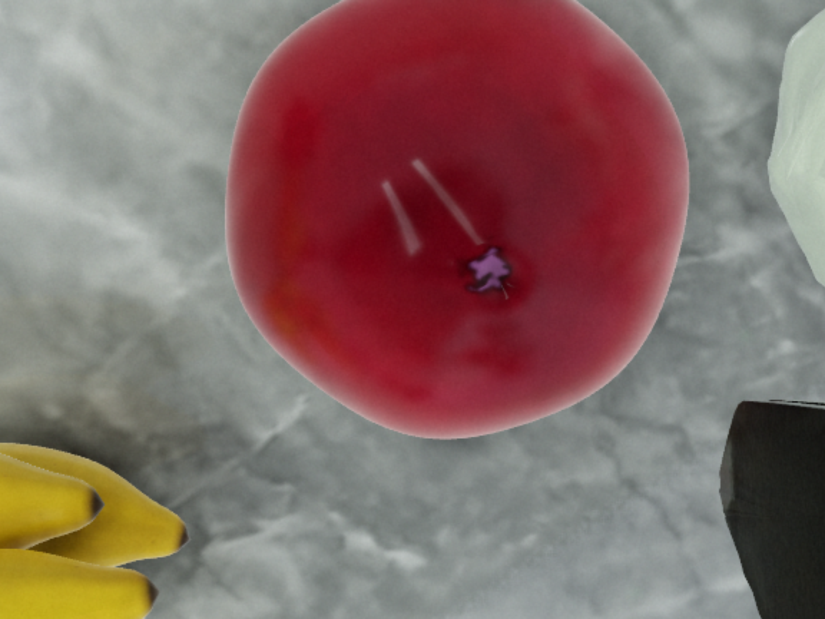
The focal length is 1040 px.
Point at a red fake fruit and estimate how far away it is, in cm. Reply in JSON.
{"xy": [504, 221], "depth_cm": 13.2}
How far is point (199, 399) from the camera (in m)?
0.211
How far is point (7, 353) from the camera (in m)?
0.205
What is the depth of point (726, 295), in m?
0.211
